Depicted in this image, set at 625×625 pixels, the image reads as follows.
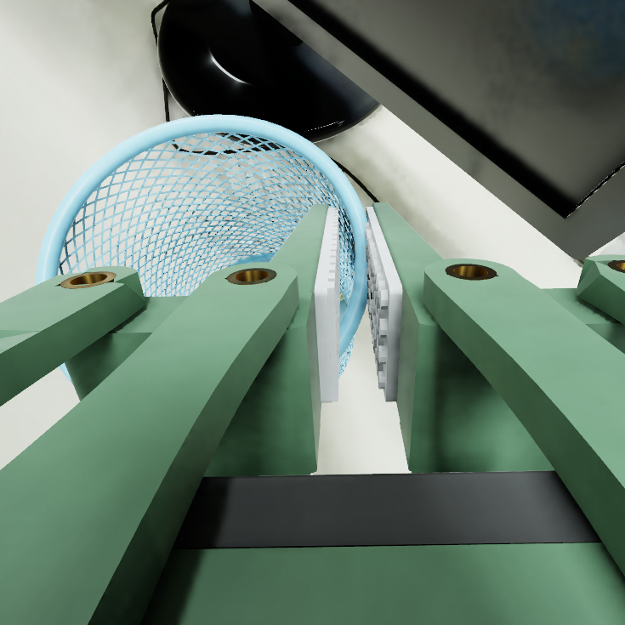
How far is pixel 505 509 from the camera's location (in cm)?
2.2

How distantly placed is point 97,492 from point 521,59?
18.2cm

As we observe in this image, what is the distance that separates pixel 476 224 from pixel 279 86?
0.602 ft

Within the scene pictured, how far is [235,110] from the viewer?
311mm

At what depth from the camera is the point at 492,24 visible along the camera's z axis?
14.2 centimetres

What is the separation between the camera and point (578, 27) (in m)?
0.121

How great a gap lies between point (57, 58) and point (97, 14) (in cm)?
5.3

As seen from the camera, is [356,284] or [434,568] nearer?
[434,568]

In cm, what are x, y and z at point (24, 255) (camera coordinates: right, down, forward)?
(-21.2, -4.1, 31.3)

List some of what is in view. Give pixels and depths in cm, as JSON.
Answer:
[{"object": "blue mesh container", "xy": [273, 133], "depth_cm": 11.7}]

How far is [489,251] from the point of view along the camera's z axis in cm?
27.8

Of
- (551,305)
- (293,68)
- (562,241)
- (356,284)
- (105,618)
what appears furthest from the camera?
(293,68)

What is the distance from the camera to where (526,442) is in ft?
0.163

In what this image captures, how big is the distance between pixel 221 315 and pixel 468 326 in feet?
0.077

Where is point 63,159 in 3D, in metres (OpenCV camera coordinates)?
(-0.194, -0.119, 0.332)

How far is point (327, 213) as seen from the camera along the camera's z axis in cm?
11.1

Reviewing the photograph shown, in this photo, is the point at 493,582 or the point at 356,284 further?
the point at 356,284

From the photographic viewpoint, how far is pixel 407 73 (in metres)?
0.194
